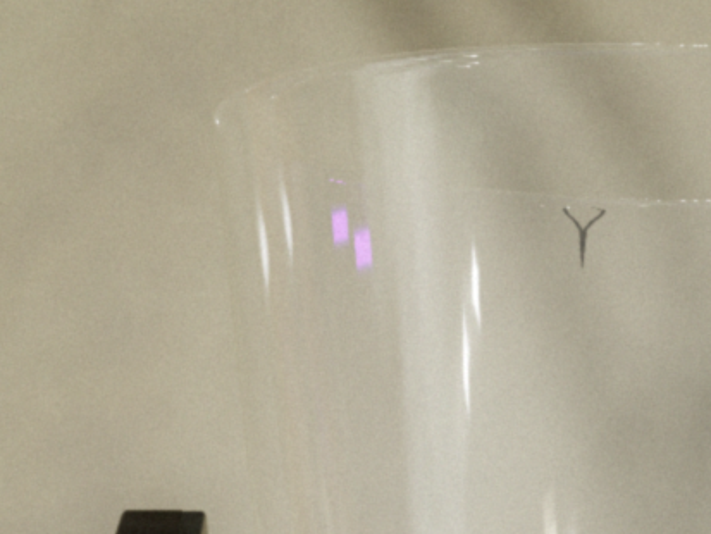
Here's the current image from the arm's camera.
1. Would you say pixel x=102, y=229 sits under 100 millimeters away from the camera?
No
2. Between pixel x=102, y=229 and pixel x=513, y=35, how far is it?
Approx. 50 millimeters
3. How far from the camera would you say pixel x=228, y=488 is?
Approx. 184 millimeters
